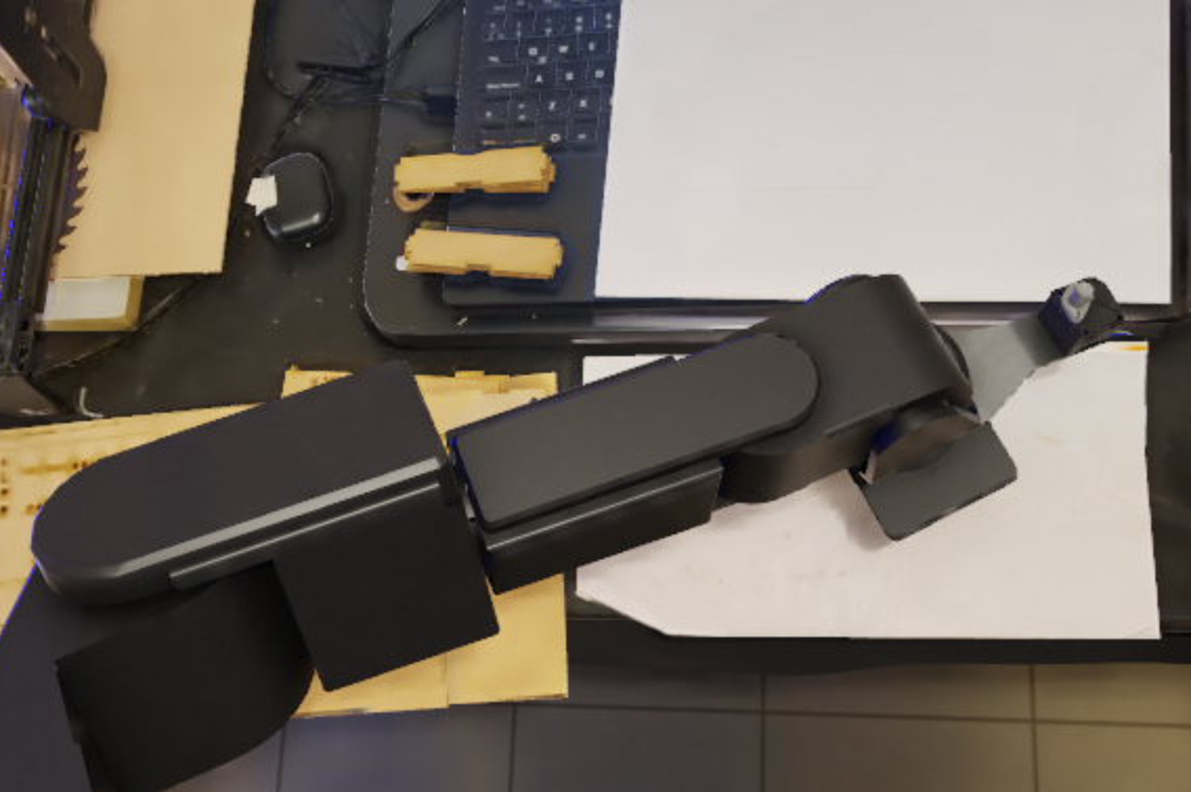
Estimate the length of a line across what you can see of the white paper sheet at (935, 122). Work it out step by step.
Physical size ≈ 30.2 cm
Edges: (610, 122), (1170, 122)
Size in the image = 1170 - 610 = 560 px
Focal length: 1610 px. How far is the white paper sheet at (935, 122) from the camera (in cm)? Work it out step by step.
Depth = focal length * physical size / size in the image = 1610 * 30.2 / 560 = 86.8 cm
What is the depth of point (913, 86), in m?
0.90
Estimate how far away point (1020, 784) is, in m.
1.55
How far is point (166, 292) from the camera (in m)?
1.04
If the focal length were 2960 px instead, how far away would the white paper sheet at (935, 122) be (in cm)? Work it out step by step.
Depth = focal length * physical size / size in the image = 2960 * 30.2 / 560 = 159.6 cm
